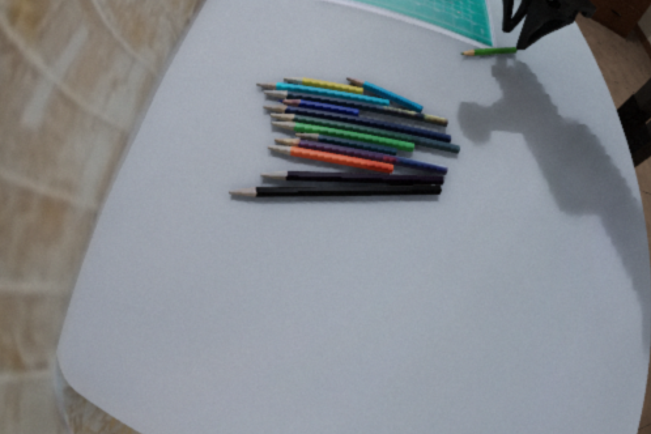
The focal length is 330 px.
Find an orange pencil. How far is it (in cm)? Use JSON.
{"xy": [331, 156], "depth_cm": 25.1}
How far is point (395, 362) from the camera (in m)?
0.193
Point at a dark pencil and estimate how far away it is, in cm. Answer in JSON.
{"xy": [313, 178], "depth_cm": 24.5}
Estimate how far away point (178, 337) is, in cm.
20.6
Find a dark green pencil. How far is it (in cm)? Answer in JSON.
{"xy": [331, 124], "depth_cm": 26.3}
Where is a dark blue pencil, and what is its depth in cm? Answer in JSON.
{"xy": [328, 115], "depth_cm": 26.7}
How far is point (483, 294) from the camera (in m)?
0.207
